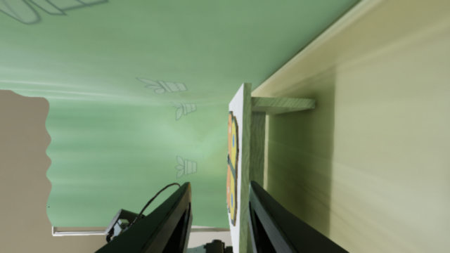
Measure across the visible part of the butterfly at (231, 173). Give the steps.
True size: about 16.9 cm
Opposite edges: (231, 222), (233, 116)
Size in the image = sqrt((233 - 231)^2 + (222 - 116)^2) = 106 px
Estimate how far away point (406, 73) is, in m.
0.096
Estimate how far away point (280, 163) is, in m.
0.281
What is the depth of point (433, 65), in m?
0.085
